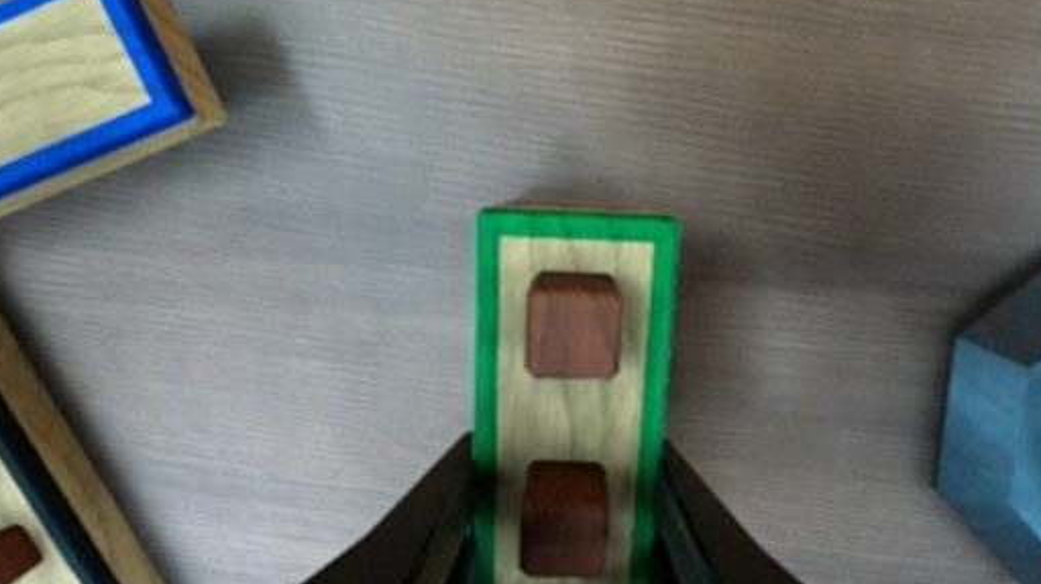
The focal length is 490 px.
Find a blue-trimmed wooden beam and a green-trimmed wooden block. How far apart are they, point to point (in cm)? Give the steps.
Blue-trimmed wooden beam: at (64, 60), depth ~ 9.8 cm
Green-trimmed wooden block: at (551, 273), depth ~ 7.3 cm
Difference in the image plane ~ 10.7 cm
Depth difference = 9.8 - 7.3 = 2.5 cm
Total distance = sqrt(difference in the image plane**2 + depth difference**2) = sqrt(10.7**2 + 2.5**2) = 11.0 cm
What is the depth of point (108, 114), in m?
0.100
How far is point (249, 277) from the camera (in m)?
0.139
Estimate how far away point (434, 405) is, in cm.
14.6
